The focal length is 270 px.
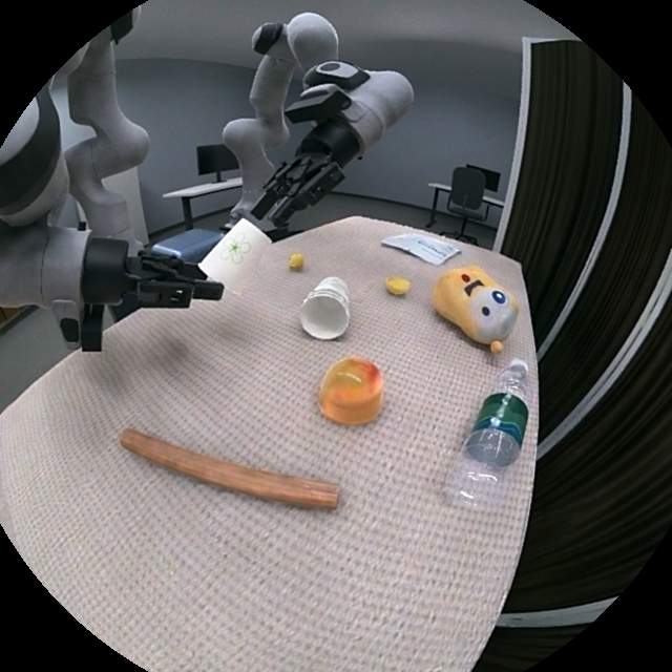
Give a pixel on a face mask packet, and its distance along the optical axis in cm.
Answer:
(436,255), 70.2 cm

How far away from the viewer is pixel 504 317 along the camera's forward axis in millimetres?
347

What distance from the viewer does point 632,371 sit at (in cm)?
30.1

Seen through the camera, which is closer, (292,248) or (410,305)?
(410,305)

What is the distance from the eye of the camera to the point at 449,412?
29.7cm

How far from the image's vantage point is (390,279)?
0.528 m

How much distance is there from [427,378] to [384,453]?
0.427 ft

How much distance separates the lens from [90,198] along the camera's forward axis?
33.8cm

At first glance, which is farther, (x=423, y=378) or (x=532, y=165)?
(x=532, y=165)

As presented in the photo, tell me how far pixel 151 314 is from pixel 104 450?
29.4 centimetres

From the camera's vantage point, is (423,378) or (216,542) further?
(423,378)

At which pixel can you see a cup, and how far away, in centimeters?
(322, 320), 42.4 centimeters

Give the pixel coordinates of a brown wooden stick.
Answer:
[245, 478]

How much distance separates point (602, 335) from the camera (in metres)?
0.452

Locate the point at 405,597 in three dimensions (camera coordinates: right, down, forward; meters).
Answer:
(0.058, 0.216, 0.136)

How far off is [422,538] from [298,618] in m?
0.130

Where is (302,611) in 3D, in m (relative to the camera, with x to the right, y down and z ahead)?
(-0.026, 0.219, 0.127)

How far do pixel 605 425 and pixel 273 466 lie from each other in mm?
676

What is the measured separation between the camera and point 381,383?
0.277m

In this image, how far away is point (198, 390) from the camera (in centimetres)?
30.3

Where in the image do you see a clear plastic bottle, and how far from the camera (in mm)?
(482, 482), 168 mm

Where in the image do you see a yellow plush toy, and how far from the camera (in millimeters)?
[490, 309], 354 millimeters
